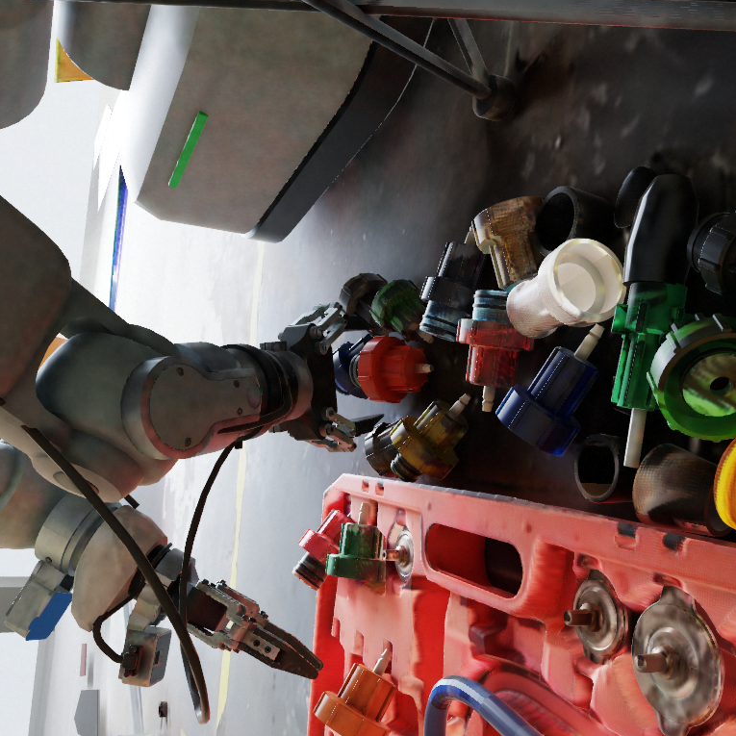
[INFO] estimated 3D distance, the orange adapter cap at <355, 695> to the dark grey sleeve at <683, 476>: 353 millimeters
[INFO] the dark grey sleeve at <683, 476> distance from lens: 389 millimeters
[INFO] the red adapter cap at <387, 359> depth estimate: 704 millimeters
